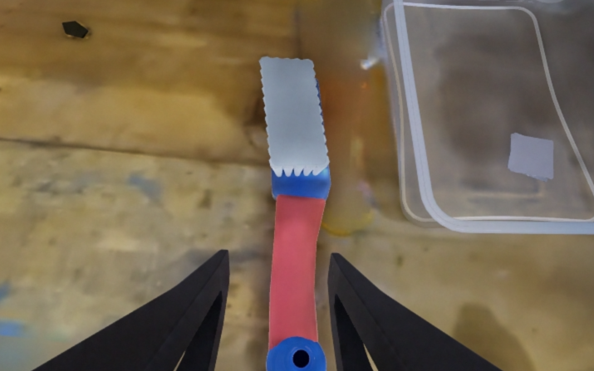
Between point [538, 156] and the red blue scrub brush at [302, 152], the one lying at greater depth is point [538, 156].
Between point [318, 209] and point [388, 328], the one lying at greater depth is point [318, 209].
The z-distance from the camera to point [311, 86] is 14.8 cm.
